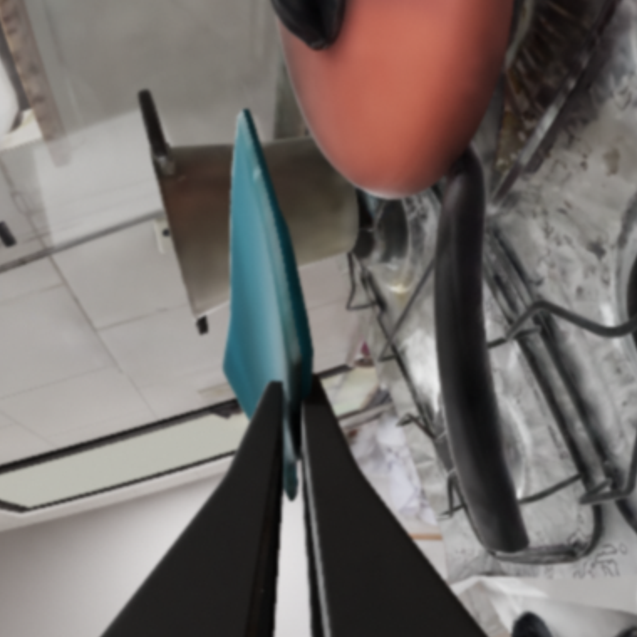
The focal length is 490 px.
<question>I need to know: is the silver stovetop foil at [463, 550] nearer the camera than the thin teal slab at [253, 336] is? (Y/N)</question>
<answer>N.</answer>
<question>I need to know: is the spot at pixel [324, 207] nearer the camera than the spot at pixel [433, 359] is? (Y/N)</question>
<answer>Y.</answer>
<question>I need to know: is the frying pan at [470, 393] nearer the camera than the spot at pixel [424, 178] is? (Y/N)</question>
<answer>Y.</answer>
